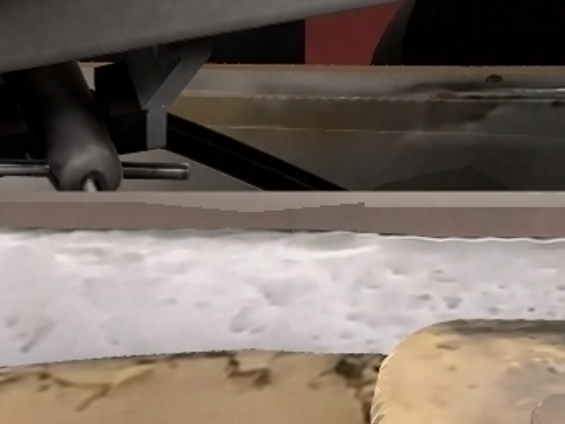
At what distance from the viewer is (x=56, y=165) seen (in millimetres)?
1131

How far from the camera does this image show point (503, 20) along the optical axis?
1910 millimetres

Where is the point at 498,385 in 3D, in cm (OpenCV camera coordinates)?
(4.1, 3.3, 87.3)

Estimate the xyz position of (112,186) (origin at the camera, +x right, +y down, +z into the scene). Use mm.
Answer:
(-42, -6, 1133)

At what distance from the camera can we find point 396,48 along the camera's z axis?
6.239 feet

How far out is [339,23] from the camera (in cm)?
267.5

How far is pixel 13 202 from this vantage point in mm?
1076

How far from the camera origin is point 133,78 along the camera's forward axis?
1.143m

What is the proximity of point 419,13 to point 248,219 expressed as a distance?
853 millimetres

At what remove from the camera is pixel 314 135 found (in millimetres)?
1352

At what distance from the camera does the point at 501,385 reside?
873 millimetres

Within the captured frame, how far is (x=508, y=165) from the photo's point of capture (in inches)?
53.36

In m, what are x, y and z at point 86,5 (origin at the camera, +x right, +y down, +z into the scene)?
(-0.047, -0.049, 1.092)
